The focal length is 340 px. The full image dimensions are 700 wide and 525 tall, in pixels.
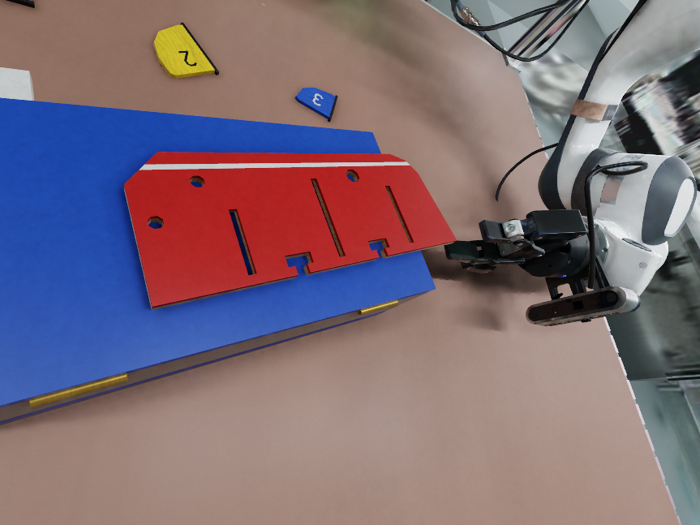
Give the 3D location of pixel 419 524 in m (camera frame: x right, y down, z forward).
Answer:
(0.067, 0.253, 0.339)

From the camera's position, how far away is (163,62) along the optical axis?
38.3cm

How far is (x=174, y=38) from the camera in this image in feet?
1.321

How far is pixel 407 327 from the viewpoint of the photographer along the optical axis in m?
0.422

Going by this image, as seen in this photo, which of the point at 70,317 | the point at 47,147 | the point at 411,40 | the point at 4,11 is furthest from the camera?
the point at 411,40

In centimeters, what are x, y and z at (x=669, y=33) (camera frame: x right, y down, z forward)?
(37.1, -26.6, 40.3)

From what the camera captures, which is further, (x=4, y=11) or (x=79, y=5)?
(x=79, y=5)

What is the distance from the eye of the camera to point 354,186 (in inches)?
12.08

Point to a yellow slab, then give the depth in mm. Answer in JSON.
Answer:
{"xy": [195, 62], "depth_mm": 405}

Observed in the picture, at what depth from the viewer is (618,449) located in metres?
0.537

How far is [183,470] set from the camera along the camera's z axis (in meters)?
0.263

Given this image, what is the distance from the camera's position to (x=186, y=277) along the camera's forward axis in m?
0.208

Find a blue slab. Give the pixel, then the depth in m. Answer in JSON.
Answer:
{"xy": [306, 97], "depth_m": 0.477}

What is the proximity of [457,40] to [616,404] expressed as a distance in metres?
0.823

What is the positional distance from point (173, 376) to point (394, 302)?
0.634 feet

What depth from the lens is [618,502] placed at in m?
0.492

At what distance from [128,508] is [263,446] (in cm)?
9.8

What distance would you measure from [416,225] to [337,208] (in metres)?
0.085

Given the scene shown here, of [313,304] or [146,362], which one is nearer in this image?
[146,362]
